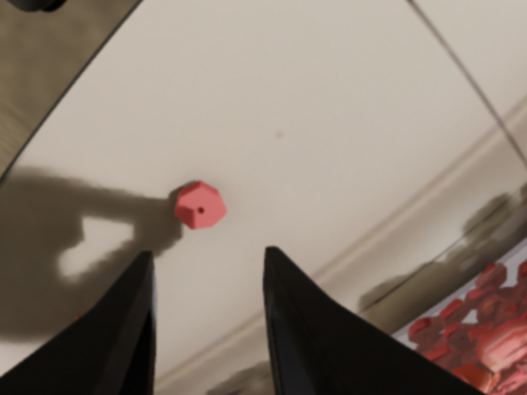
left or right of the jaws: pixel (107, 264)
Looks like left.
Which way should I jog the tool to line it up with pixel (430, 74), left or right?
It's right for pixel (430, 74).
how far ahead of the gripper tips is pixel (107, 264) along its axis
I'd say 3 cm.
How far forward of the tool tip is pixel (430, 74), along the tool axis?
Pixel (430, 74): 3 cm.
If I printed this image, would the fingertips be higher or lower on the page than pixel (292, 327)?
In the image, the fingertips appear higher than pixel (292, 327).
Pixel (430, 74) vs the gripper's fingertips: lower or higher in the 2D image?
Pixel (430, 74) is higher in the 2D image.
